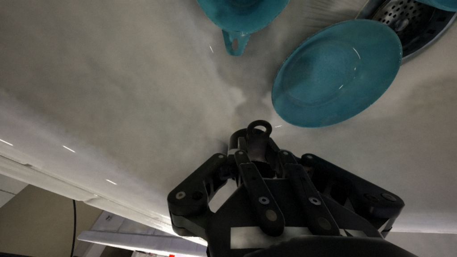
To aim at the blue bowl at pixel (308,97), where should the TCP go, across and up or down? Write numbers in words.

One hundred seven millimetres to the right; forty-six millimetres up.

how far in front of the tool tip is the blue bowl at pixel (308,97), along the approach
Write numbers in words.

Ninety-one millimetres.

